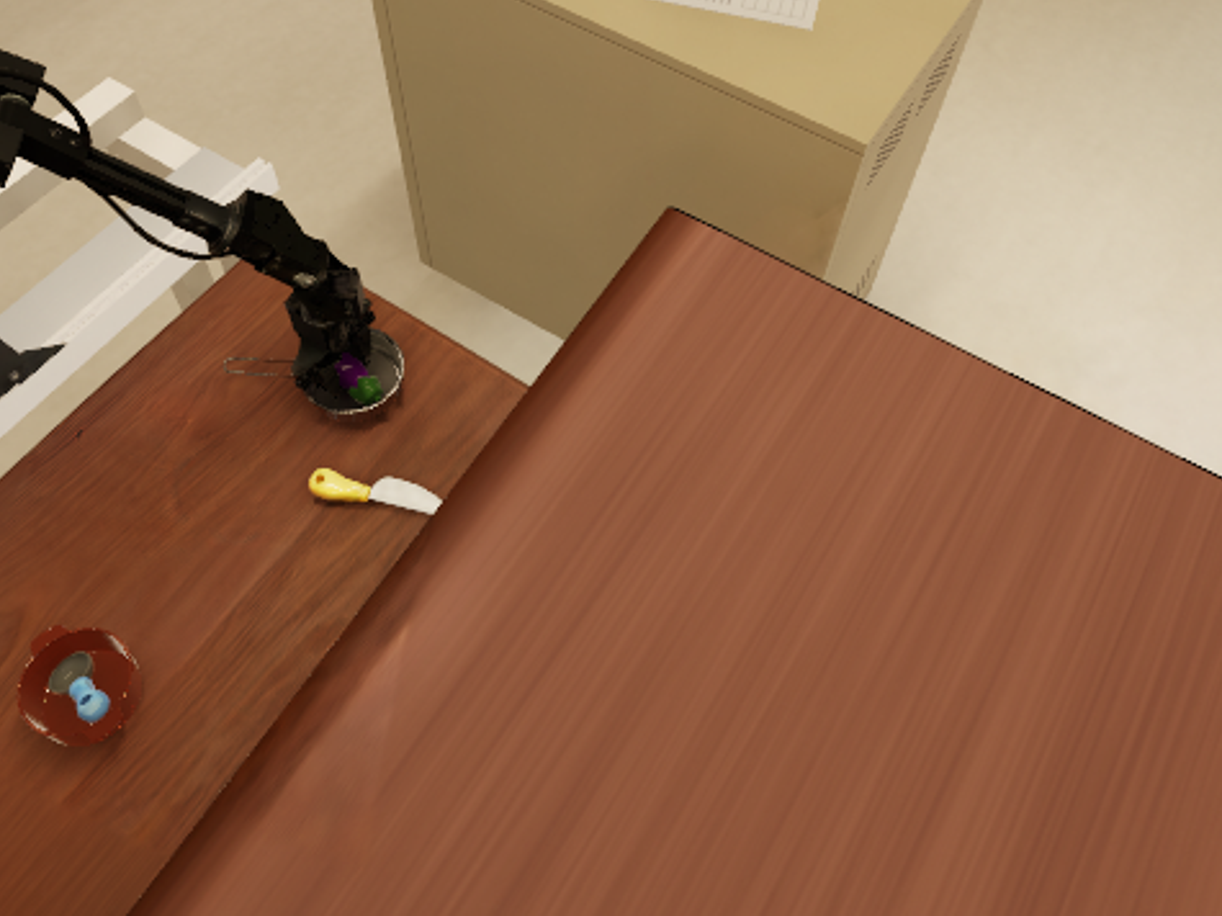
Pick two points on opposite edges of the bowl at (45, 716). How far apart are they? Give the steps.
Actual size ≈ 9.1 cm
Edge pixels: (18, 685), (140, 685)
Size in the image = 140 - 18 = 122 px
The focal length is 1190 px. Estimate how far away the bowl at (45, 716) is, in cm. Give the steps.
Depth = focal length * actual size / size in the image = 1190 * 9.1 / 122 = 88.8 cm
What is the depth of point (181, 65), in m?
2.373
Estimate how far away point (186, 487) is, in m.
1.066
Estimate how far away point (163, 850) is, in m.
0.888
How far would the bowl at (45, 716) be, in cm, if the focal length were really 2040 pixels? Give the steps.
Depth = focal length * actual size / size in the image = 2040 * 9.1 / 122 = 152.2 cm
